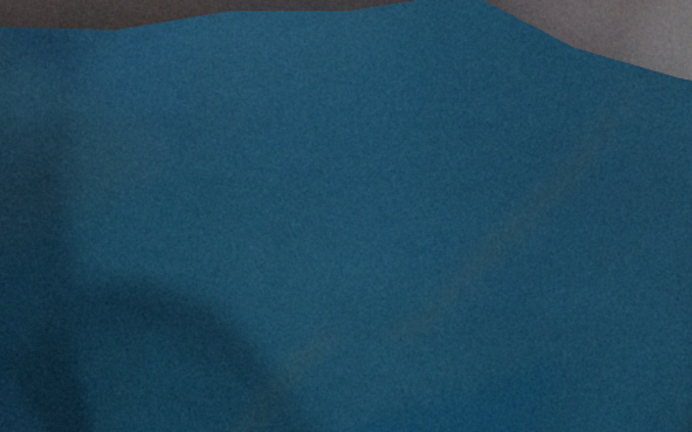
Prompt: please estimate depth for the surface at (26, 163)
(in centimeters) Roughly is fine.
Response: ~3 cm

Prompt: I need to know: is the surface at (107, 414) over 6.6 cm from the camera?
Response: no

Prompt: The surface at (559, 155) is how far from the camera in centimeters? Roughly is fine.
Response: ~3 cm

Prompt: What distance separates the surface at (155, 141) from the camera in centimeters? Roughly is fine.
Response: ~3 cm

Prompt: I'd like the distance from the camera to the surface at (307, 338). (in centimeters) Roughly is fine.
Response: ~4 cm

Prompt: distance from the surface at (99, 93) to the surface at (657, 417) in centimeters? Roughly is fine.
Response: ~5 cm

